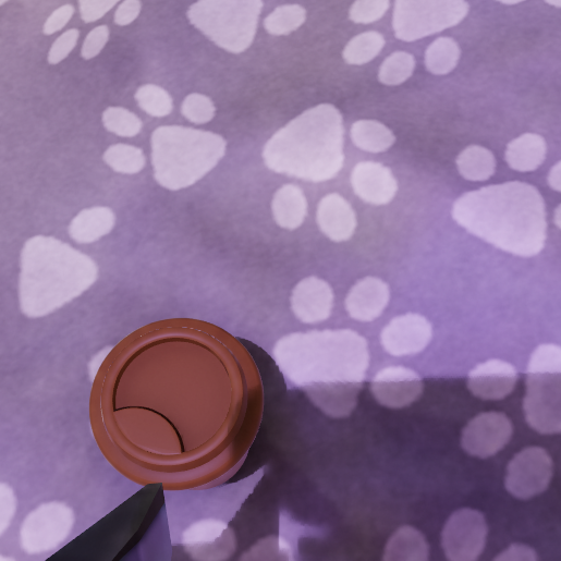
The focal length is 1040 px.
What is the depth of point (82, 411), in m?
0.235
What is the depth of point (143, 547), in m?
0.123
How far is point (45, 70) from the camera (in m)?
0.281
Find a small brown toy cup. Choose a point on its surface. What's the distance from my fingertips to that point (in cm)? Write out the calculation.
Where the fingertips would meet: at (376, 505), depth ≈ 13.7 cm
Small brown toy cup: at (186, 403), depth ≈ 19.5 cm
Ahead = object depth - fingertip depth = 19.5 - 13.7 = 5.8 cm
Right of the fingertips ≈ -3.2 cm
Down from the fingertips ≈ -0.5 cm
Distance = sqrt(ahead^2 + right^2 + down^2) = sqrt(5.8^2 + (-3.2)^2 + (-0.5)^2) = 6.6 cm
